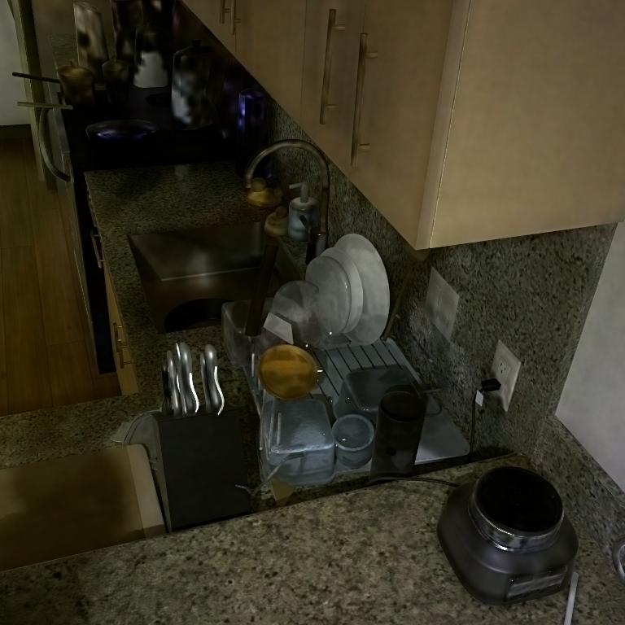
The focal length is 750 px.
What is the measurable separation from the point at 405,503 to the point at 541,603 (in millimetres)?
249

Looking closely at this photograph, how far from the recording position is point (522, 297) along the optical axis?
126.5cm

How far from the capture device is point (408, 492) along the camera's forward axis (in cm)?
123.3

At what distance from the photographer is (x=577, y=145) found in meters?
0.938

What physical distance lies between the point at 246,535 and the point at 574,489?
1.714ft

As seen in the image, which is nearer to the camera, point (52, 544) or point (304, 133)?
point (52, 544)

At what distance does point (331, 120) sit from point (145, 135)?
4.757ft

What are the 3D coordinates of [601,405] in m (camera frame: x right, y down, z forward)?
(0.439, 0.141, 1.142)

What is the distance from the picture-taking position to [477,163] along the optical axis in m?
0.901

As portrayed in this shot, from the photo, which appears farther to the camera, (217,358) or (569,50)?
(217,358)

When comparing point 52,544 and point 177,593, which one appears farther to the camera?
point 52,544

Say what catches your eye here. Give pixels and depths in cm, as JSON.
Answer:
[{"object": "knife", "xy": [219, 406], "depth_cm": 119.9}]

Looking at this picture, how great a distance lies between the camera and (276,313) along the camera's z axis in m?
1.593

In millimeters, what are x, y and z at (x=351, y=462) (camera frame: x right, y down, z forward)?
(73, 277, 1388)

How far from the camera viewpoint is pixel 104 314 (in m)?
2.739

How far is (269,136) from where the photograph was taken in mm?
2488

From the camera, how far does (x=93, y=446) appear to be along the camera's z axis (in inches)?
56.10

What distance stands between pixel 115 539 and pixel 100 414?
0.329m
